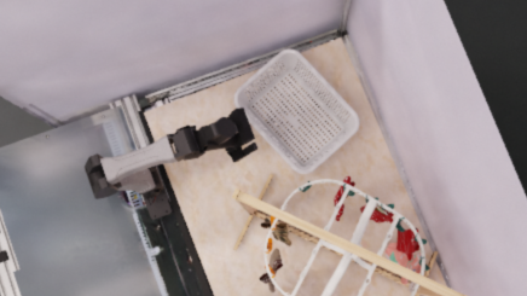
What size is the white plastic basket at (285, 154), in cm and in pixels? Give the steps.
True size: about 35.5 cm
Edges: (259, 70), (334, 152)
Apparent size = sqrt((334 - 259)^2 + (152 - 70)^2) = 111 px
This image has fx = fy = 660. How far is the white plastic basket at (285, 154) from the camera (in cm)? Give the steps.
Depth = focal length * true size / apparent size = 660 * 35.5 / 111 = 211.1 cm
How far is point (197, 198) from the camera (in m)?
2.13
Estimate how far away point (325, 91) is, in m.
2.11
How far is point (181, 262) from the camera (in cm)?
210.7
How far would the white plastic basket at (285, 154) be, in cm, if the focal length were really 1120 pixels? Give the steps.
Depth = focal length * true size / apparent size = 1120 * 35.5 / 111 = 358.2 cm
